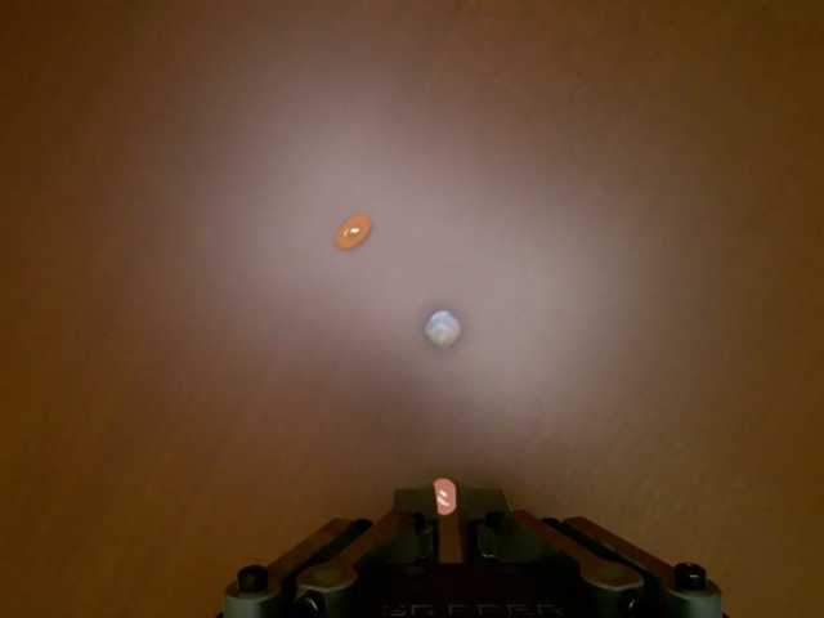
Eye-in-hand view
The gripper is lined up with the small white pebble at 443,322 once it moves zero centimetres to the right and six centimetres up.
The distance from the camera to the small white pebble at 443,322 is twenty-eight centimetres.
